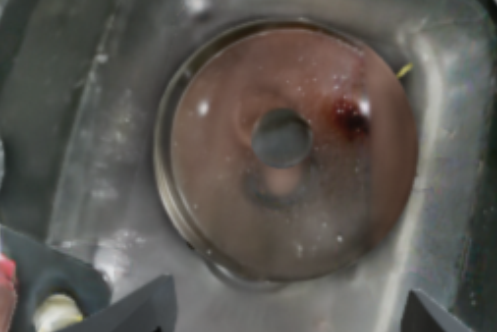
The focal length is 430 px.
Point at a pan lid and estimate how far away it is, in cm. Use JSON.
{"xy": [323, 160], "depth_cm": 33.9}
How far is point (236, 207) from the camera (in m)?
0.344
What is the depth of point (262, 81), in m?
0.345
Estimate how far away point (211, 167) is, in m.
0.345
